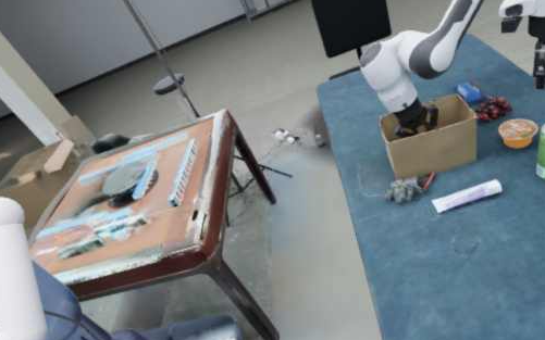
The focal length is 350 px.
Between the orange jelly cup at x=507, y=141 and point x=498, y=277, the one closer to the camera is point x=498, y=277.
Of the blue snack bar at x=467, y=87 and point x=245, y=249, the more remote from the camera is point x=245, y=249.
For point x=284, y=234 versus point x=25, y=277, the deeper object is point x=284, y=234.
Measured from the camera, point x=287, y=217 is 2.21 meters away.
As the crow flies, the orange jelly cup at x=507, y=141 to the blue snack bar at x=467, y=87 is 0.31 meters.
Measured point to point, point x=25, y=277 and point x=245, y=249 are 1.49 meters apart.
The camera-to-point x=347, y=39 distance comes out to 2.29 meters.
